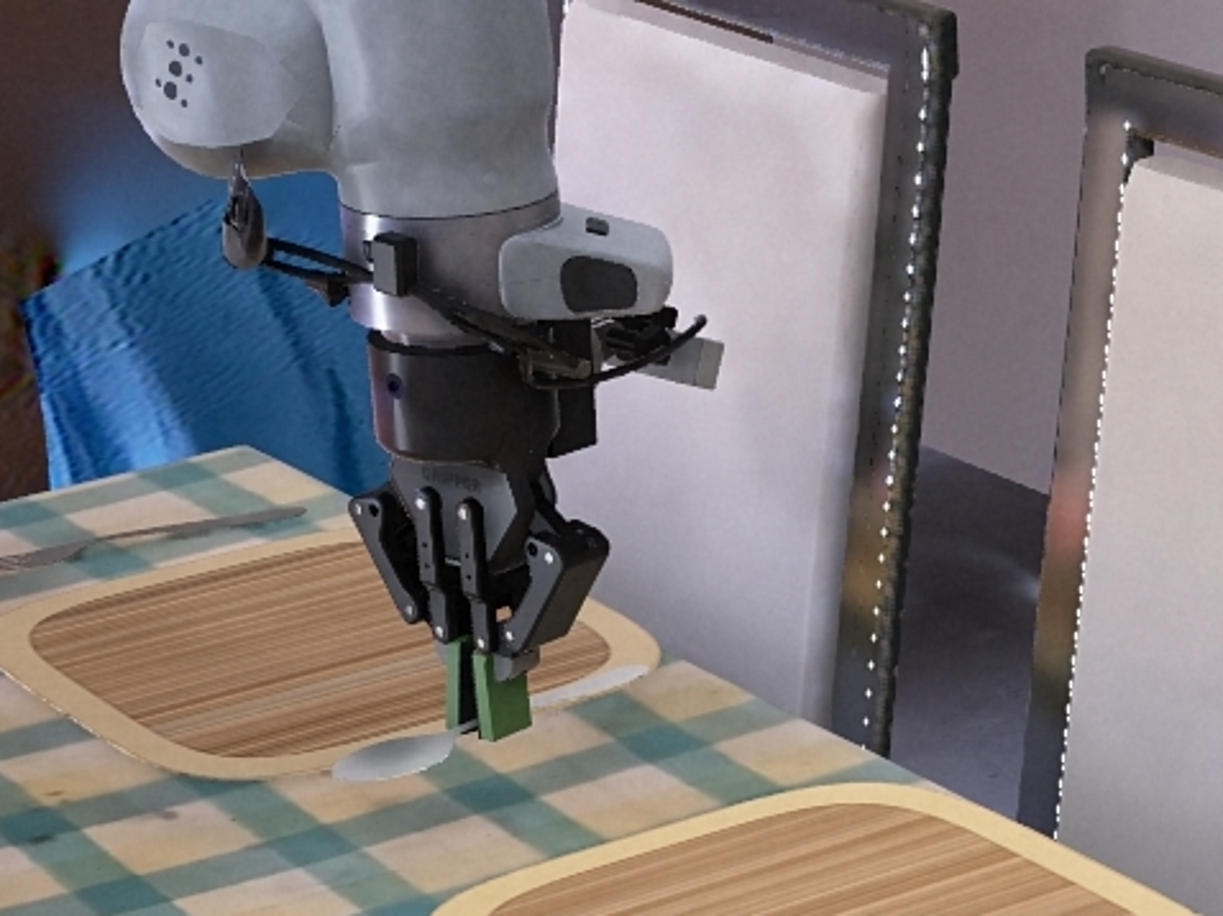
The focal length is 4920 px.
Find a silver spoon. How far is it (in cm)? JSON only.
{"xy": [436, 748], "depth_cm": 203.4}
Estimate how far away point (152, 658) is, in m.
2.218
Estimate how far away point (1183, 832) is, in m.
2.054
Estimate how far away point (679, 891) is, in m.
1.956
